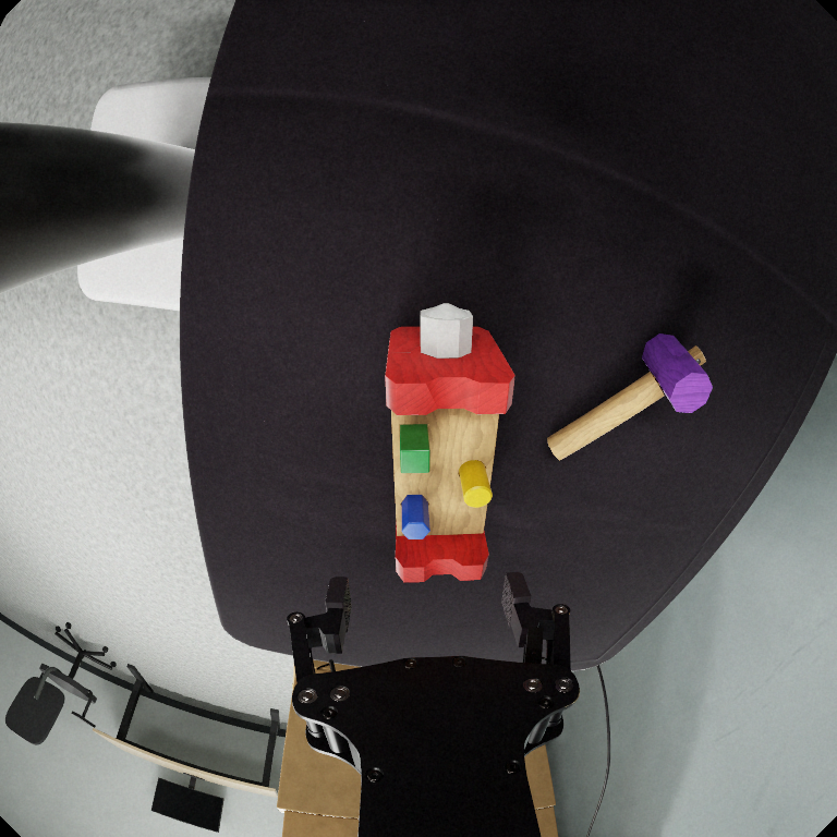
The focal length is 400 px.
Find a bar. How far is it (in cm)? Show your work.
Pixel: (439, 329)
Opposite edges: (446, 302), (446, 358)
Apparent size = 358 - 302 = 56 px
Physical size: about 2.8 cm
Depth = focal length * physical size / apparent size = 400 * 2.8 / 56 = 20.0 cm
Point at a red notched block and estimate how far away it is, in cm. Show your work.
Pixel: (489, 393)
Opposite edges: (385, 371), (511, 371)
Apparent size = 511 - 385 = 126 px
Physical size: about 5.9 cm
Depth = focal length * physical size / apparent size = 400 * 5.9 / 126 = 18.7 cm
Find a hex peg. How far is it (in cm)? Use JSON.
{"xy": [419, 523], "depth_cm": 21.9}
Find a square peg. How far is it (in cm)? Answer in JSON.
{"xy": [414, 436], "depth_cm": 20.4}
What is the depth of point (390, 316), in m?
0.241
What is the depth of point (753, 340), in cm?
24.8
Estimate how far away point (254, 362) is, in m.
0.253
